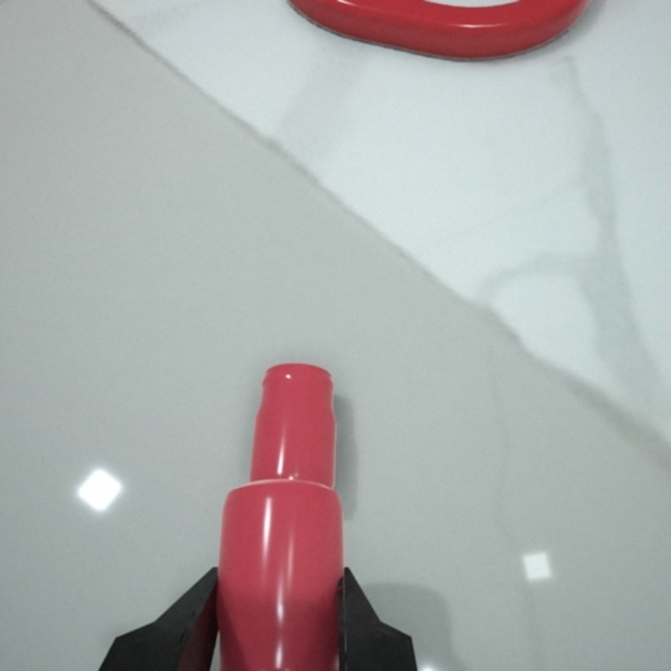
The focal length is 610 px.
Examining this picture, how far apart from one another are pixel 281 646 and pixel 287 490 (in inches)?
1.15

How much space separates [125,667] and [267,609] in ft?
0.098

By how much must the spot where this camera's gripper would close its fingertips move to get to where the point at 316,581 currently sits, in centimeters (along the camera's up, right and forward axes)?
(0.5, 0.8, -1.6)

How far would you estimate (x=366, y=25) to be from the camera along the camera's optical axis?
302mm

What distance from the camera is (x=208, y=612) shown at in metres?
0.119

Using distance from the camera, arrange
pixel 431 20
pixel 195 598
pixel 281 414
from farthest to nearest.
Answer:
pixel 431 20 → pixel 281 414 → pixel 195 598

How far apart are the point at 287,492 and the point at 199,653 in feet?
0.110

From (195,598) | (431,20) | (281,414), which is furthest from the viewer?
(431,20)

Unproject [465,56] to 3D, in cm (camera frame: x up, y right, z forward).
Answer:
(13.7, 6.4, 30.1)

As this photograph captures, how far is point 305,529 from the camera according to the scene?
0.126m

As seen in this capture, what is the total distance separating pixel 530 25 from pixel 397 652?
28.8 cm

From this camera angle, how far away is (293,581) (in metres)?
0.121

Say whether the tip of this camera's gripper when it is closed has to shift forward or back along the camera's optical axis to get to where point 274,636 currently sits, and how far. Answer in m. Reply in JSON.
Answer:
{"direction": "back", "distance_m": 0.022}

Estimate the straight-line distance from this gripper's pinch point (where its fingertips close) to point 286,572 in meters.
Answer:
0.019

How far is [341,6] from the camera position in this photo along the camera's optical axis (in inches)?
11.81

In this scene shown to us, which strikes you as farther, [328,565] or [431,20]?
[431,20]

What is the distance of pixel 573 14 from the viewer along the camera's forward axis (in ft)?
0.991

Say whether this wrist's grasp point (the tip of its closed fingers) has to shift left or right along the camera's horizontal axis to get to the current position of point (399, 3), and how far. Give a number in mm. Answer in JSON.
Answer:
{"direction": "right", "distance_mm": 43}

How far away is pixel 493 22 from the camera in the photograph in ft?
0.947

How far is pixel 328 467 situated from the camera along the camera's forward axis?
7.60 inches

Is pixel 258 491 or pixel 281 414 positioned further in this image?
pixel 281 414

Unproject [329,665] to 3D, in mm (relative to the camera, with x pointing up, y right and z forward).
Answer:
(-65, -1, 120)

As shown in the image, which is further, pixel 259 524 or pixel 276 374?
pixel 276 374

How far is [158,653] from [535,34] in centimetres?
30.5

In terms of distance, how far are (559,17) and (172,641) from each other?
0.312 metres

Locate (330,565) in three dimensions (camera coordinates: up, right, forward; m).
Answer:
(-0.048, -0.001, 0.127)

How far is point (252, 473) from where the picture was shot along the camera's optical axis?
0.192 metres
